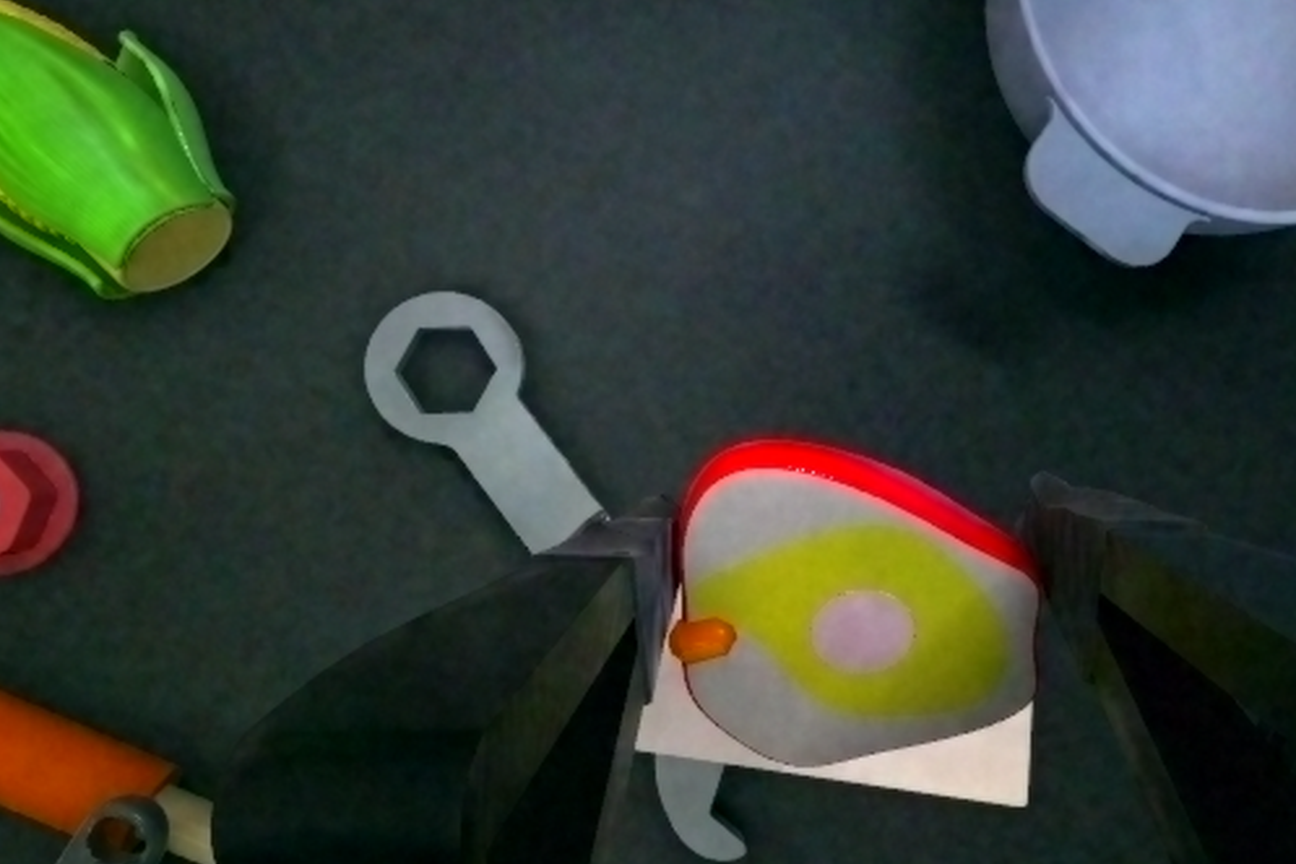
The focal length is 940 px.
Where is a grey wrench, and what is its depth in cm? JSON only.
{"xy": [487, 430], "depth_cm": 23.5}
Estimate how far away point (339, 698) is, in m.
0.080
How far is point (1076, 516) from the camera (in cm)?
12.4
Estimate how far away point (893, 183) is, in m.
0.262
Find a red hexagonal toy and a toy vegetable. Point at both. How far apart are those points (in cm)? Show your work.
Red hexagonal toy: at (32, 472), depth ≈ 22.1 cm
Toy vegetable: at (50, 100), depth ≈ 19.3 cm
Offset in the image plane ≈ 8.3 cm
Depth offset = 22.1 − 19.3 = 2.8 cm
Distance = √(offset in the image plane² + depth offset²) = √(8.3² + 2.8²) = 8.8 cm
